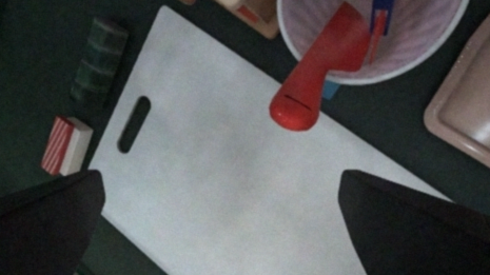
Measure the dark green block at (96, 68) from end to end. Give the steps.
Actual span ≈ 10.5 cm
Edges: (84, 108), (112, 22)
Apparent span = √((112 - 84)² + (108 - 22)²) = 90 px
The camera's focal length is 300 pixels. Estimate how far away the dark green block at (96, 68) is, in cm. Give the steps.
Depth = focal length × actual span / apparent span = 300 × 10.5 / 90 = 35.0 cm
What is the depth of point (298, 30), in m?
0.21
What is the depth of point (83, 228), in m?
0.08
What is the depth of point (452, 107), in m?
0.25
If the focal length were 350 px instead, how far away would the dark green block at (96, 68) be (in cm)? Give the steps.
Depth = focal length × actual span / apparent span = 350 × 10.5 / 90 = 40.8 cm
